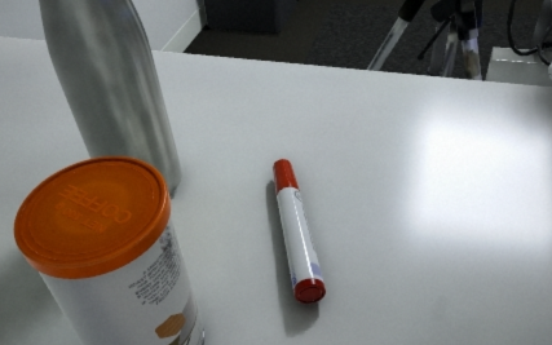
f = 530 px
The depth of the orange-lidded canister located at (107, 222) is 10 inches.
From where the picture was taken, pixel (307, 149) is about 19 inches away.
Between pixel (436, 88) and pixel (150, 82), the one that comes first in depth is pixel (150, 82).
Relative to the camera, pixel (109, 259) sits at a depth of 9 inches.
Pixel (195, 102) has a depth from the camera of 22 inches.
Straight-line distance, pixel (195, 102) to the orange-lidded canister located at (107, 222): 13 inches.
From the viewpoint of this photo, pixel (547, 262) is 15 inches away.
